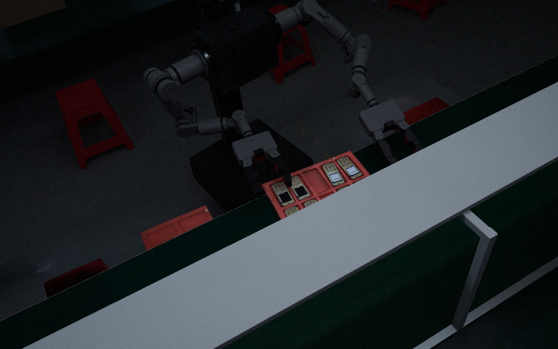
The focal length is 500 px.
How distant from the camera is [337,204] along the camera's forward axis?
1.38 metres

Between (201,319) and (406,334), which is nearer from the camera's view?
(201,319)

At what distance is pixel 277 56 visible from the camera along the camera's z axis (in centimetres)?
232.9

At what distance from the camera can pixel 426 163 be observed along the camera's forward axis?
145.8cm

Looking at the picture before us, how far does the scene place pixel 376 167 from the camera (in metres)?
2.21

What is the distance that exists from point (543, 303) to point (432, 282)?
0.36 metres

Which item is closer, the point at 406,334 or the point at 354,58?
the point at 406,334

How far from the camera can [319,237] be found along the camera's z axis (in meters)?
1.31

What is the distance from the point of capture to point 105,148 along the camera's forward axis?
3514mm

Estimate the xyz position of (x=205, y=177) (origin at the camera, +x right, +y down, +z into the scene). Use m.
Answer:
(-0.416, 0.017, 2.823)

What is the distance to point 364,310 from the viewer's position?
174.4cm

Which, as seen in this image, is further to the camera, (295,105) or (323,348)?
(295,105)

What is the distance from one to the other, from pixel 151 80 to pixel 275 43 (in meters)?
0.59

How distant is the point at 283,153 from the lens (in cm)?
285.9

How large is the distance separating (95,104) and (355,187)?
244.7 centimetres

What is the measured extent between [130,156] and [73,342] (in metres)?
2.53

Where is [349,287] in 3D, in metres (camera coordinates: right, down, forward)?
(0.257, 0.412, 1.811)
